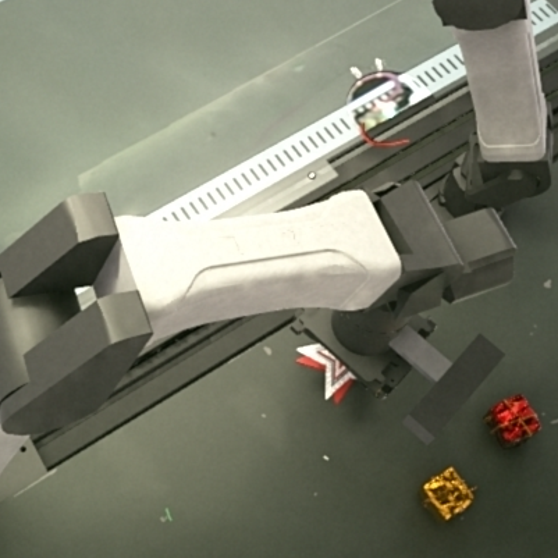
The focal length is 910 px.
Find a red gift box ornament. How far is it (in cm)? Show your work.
Pixel: (521, 422)
Edges: (498, 402), (525, 442)
Span in pixels = √((525 - 498)² + (442 - 402)²) = 48 px
True span ≈ 4.3 cm
Distance = focal length · true span / span in pixels = 910 · 4.3 / 48 = 81.5 cm
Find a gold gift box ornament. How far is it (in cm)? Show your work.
Pixel: (443, 504)
Edges: (428, 509), (463, 481)
Span in pixels = √((463 - 428)² + (509 - 481)²) = 45 px
True span ≈ 3.9 cm
Distance = focal length · true span / span in pixels = 910 · 3.9 / 45 = 78.9 cm
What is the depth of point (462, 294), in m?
0.67
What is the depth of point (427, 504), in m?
0.80
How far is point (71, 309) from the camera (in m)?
0.54
